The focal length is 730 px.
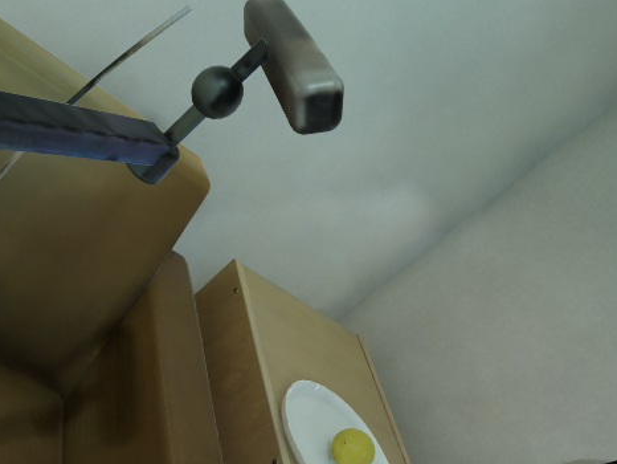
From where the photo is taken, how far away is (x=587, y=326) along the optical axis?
4.693ft

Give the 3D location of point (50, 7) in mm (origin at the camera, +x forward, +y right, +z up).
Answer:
(1228, -434, 377)

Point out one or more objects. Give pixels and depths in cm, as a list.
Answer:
- white plate (314, 405): 124.8 cm

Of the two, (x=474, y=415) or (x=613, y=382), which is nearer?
(x=613, y=382)

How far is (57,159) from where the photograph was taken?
1.065 meters

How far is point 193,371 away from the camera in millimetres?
1121

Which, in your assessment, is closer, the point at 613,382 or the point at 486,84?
the point at 613,382

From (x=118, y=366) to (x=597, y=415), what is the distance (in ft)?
2.699

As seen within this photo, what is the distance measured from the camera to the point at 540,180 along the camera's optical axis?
5.497 feet

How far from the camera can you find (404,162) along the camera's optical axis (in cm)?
161.7

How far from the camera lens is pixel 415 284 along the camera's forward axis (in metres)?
1.761

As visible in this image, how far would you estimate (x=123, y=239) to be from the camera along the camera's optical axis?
1156 mm

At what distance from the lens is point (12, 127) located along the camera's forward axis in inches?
14.05

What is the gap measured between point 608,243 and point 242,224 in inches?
27.84

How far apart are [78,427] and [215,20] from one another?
739 millimetres

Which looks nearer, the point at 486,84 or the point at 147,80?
the point at 147,80

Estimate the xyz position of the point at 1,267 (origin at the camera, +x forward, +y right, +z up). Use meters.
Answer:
(1.075, -0.471, -0.051)

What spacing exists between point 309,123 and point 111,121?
0.391ft
